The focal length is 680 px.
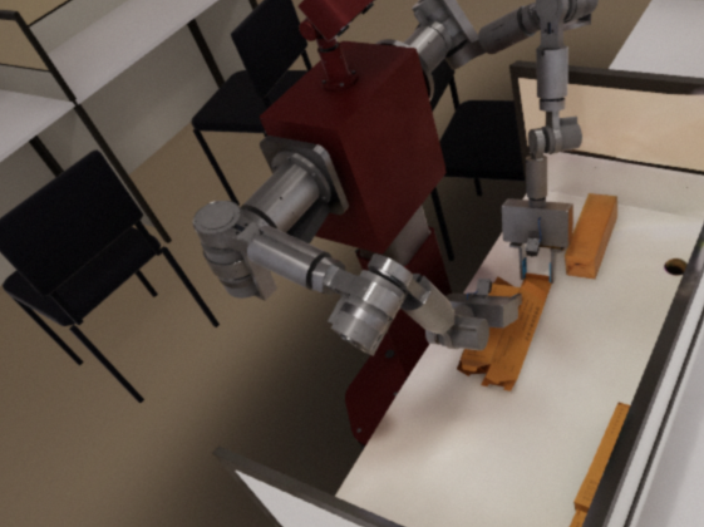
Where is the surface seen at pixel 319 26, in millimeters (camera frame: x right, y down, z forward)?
(-49, -373, 1119)

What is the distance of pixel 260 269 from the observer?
112.4 centimetres

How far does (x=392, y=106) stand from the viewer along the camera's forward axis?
4.116ft

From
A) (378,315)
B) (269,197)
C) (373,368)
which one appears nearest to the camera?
(378,315)

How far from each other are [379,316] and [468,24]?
81.9 centimetres

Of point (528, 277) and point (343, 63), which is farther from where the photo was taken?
point (528, 277)

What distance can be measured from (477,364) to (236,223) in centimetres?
54.3

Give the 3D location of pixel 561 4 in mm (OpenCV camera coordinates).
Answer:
(377, -470, 1219)

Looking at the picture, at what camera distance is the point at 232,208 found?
1.091 metres

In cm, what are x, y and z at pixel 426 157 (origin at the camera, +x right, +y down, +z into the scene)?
(14.9, -21.4, 138.5)

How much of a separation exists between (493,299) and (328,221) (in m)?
0.357

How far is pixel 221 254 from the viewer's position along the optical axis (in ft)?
3.581

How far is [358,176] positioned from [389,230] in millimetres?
159

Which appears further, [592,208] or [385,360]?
[385,360]

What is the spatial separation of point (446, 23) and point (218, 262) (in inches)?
28.75

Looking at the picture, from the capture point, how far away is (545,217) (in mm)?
1381

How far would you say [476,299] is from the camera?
130.6 cm

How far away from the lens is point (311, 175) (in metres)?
1.184

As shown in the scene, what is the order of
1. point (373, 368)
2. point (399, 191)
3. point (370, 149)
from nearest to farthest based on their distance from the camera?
point (370, 149), point (399, 191), point (373, 368)

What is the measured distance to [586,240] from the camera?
1440 mm

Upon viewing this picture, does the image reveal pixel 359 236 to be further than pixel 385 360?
No

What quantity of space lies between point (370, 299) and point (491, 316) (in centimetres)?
41.6

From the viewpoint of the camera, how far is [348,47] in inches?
53.14
